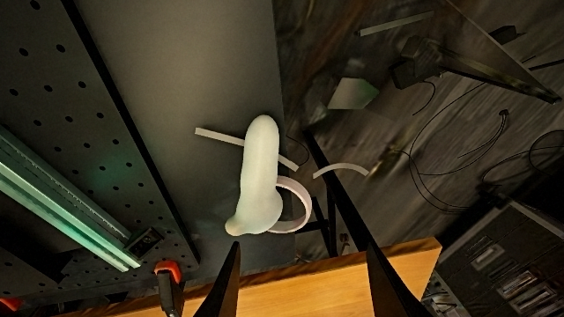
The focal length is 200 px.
Tell me the distance between the camera and the hand controller at pixel (256,202).
A. 20.4 cm
B. 43.0 cm
-> A.
Which sits closer to the camera, the spot at pixel (448,201) or the spot at pixel (83,265), in this frame?
A. the spot at pixel (83,265)
B. the spot at pixel (448,201)
-> A.
Say the depth of the spot at pixel (538,245).
A. 106.5 cm
B. 55.2 cm
-> A.
Give me the range from the camera to the spot at pixel (93,12).
A. 8.2 cm
B. 14.9 cm
-> B.
depth check: the spot at pixel (279,87) beyond the spot at pixel (380,200)?
A. No
B. Yes
-> A.
Distance of the spot at pixel (376,9) from the lens?
A. 9.6 cm
B. 39.2 cm
C. 19.4 cm
D. 79.3 cm
-> D.
Tell me the distance between the spot at pixel (93,12) and the hand controller at pixel (256,202).
A. 35.0 cm
B. 19.7 cm
-> B.
